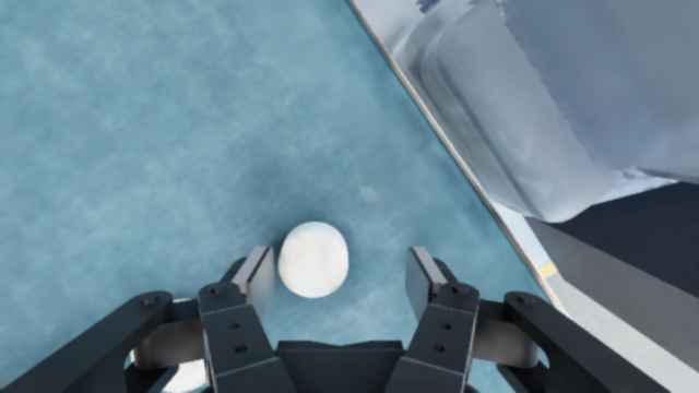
Comparing the surface at column 141, row 7 and the surface at column 458, row 276, the more distant object is the surface at column 458, row 276.
The nearer to the camera, of the surface at column 285, row 259 and the surface at column 172, row 310, is the surface at column 172, row 310.
From the surface at column 285, row 259 to the surface at column 683, row 67 it is 23.8cm.
The camera's distance to the surface at column 683, row 67 is greater than its distance to the surface at column 179, row 153 by 3.3cm.
The surface at column 179, row 153 lies at a distance from the surface at column 458, row 276 of about 14.8cm.
Along the camera's viewing axis, the surface at column 102, row 284 is 17.1cm out.
